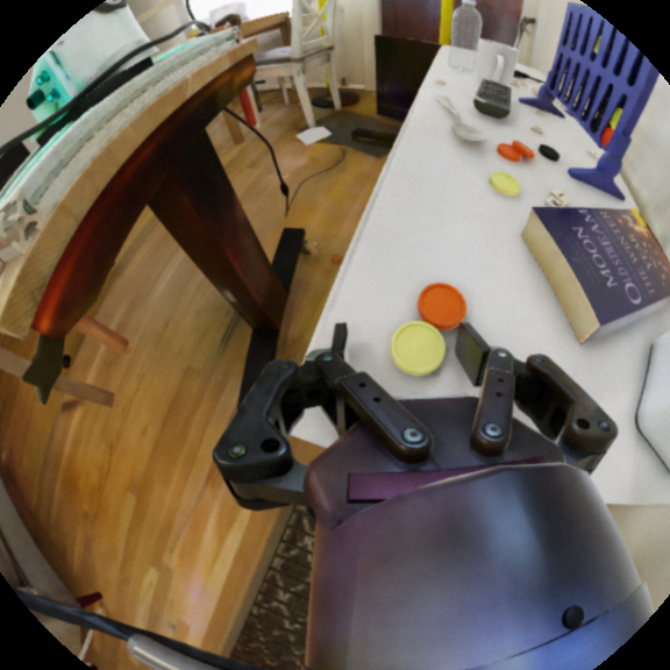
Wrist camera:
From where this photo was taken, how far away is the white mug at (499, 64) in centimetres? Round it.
28

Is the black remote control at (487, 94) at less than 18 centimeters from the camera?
No.

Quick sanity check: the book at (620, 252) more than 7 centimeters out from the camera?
Yes.

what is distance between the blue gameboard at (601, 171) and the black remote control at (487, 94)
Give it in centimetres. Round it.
21

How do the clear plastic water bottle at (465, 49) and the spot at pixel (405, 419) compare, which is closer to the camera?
spot at pixel (405, 419)

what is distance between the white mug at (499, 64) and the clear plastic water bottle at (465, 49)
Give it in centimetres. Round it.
14

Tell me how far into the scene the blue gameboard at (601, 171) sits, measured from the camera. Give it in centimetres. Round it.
20

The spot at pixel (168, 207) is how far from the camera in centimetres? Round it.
34

